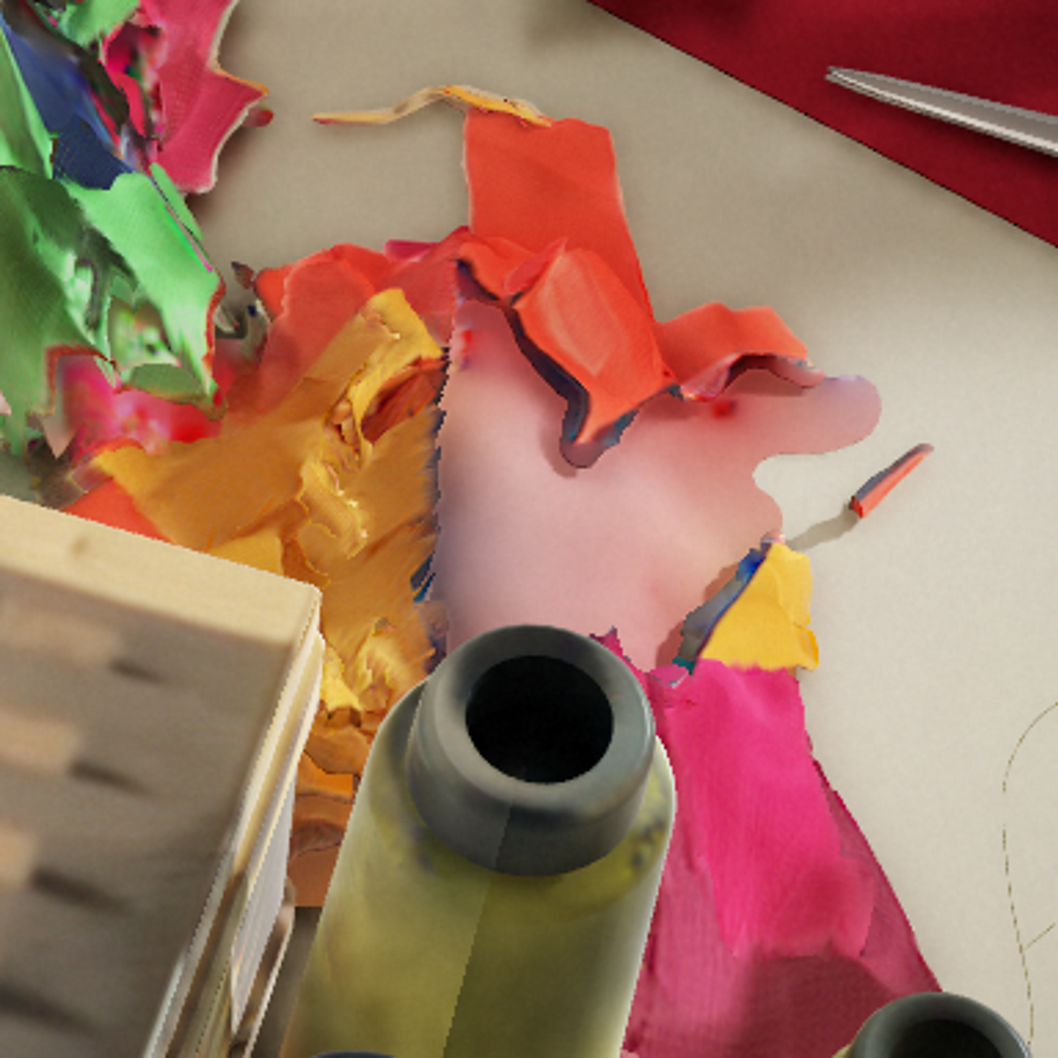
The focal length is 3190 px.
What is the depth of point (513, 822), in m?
0.531
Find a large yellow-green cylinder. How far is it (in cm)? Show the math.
Pixel: (475, 877)
Endpoints: (347, 825), (655, 897)
Span in pixels = sqrt((655 - 347)^2 + (897 - 825)^2) = 316 px
True span ≈ 5.6 cm
Distance = focal length * true span / span in pixels = 3190 * 5.6 / 316 = 56.5 cm
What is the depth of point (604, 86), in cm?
88.4
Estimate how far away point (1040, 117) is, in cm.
88.1
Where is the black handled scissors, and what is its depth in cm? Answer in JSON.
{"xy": [990, 114], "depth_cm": 88.0}
